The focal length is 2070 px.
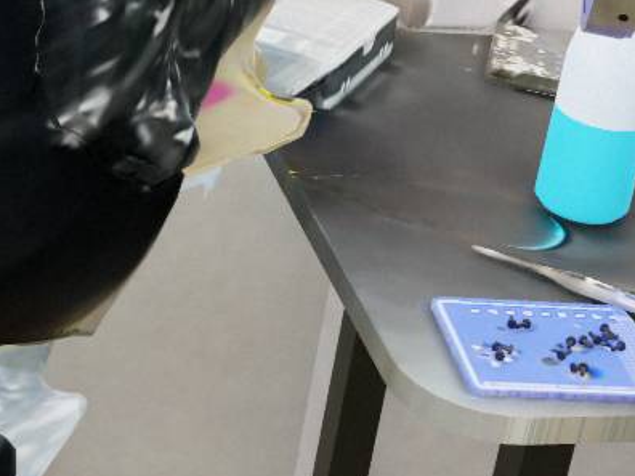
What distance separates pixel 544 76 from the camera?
1.721 metres

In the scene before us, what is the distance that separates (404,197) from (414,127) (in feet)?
0.423

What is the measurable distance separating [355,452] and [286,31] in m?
0.475

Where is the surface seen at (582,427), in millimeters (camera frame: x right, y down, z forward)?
(163, 116, 1272)

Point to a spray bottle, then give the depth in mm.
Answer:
(592, 76), 1457 mm

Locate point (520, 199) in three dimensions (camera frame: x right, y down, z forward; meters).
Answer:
(0.150, -0.028, 1.530)

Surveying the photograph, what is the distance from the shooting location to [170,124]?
1331 millimetres

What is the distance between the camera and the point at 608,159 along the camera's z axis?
4.858ft

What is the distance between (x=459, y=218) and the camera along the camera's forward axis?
1.485m

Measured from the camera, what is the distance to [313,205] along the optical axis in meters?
1.465

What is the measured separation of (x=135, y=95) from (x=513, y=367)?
296 mm

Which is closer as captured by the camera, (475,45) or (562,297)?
(562,297)

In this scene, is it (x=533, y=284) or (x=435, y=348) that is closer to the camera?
(x=435, y=348)

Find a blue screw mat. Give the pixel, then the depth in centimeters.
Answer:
(472, 324), 133.8 centimeters

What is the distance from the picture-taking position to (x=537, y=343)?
1.329 m

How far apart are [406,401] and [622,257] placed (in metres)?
0.265

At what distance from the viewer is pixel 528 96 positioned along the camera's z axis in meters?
1.708

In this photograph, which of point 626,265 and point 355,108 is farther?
point 355,108

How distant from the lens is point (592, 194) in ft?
4.900
